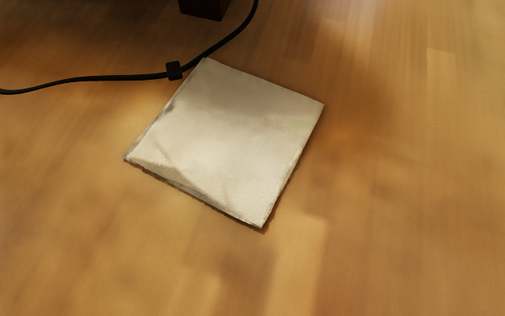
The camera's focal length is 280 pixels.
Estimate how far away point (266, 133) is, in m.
0.469
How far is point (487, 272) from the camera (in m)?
0.395
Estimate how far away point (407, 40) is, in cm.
59.5
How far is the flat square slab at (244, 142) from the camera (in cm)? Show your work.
Actual size ≈ 24.9 cm
Opposite edges: (168, 102), (293, 168)
Size in pixels = √((293 − 168)² + (168 − 102)²) = 141 px
Depth = focal length × actual size / size in pixels = 280 × 24.9 / 141 = 49.4 cm
